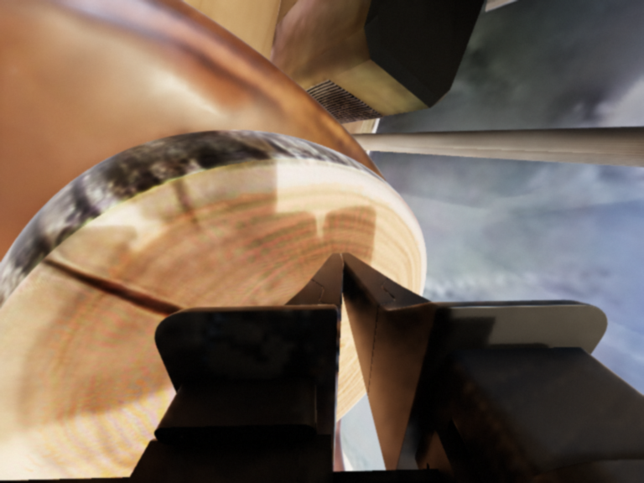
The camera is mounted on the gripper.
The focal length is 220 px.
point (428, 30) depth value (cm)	30.0
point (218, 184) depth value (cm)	11.2
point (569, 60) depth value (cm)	37.9
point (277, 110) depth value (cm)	19.3
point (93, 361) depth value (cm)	11.3
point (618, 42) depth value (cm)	33.8
